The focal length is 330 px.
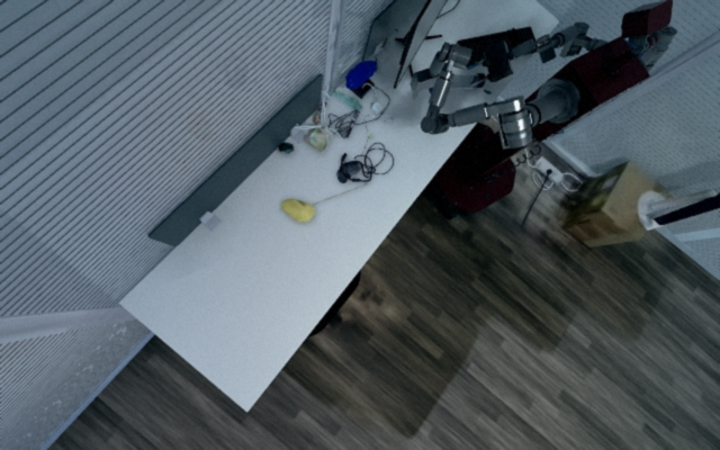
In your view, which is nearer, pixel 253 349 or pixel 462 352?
pixel 253 349

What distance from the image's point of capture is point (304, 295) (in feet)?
4.291

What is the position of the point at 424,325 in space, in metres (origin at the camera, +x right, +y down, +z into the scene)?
(0.411, 0.640, 2.117)

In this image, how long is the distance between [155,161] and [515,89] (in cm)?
235.1

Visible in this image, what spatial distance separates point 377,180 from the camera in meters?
1.451

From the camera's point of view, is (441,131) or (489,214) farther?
(489,214)

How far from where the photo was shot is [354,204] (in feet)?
4.636

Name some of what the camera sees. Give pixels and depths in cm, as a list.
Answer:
- carton (617, 215): 207.2 cm
- black computer monitor (412, 36): 115.0 cm

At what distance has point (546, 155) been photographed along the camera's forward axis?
251.6 cm

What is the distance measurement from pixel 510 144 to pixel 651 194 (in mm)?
1678

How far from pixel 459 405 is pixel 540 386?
575 mm

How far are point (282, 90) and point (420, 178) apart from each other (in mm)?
687

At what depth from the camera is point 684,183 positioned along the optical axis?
2.136 m

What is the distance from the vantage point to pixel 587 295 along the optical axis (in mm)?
2354

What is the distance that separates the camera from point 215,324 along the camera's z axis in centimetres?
123.5

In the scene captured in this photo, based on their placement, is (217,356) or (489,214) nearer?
(217,356)

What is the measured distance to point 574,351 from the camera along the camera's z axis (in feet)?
7.401

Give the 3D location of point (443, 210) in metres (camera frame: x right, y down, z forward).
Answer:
(0.551, -0.092, 2.190)
